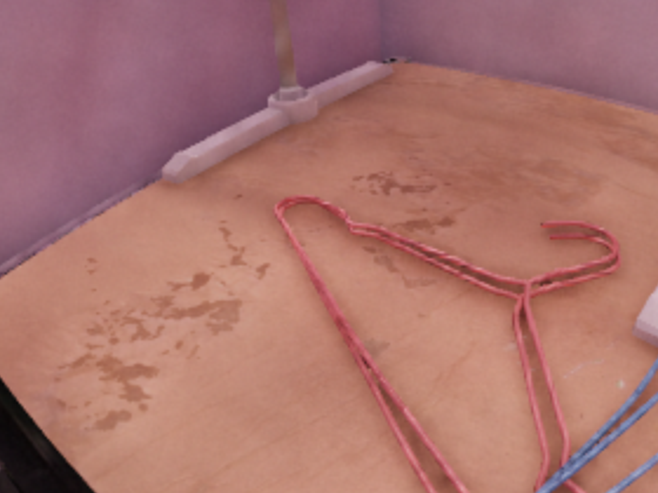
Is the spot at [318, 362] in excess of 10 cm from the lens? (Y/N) Y.
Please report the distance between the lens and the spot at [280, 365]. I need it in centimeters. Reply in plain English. Estimated at 34.8 cm.
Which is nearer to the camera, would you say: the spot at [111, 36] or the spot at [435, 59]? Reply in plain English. Pretty sure it's the spot at [111, 36].
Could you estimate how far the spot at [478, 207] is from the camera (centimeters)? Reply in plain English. Somewhere near 47.3 cm.
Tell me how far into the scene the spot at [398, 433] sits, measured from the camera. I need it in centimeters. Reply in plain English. Somewhere near 28.9 cm.
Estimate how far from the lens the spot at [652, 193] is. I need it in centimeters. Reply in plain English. It's roughly 46.6 cm from the lens.
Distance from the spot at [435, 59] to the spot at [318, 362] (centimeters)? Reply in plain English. It comes to 63.8 cm.
